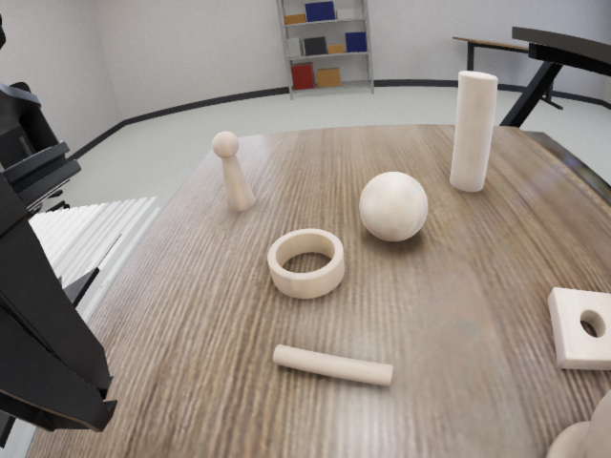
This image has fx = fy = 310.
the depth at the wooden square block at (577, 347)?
0.092 m.

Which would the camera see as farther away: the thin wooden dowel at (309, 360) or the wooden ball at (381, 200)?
The wooden ball.

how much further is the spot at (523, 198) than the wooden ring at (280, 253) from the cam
0.030 m.

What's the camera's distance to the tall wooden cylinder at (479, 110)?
0.177 m.

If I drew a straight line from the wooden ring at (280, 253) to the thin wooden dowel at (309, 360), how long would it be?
0.069 m.

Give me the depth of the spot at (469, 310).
0.134 m.

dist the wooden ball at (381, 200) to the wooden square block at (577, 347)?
0.126 m.

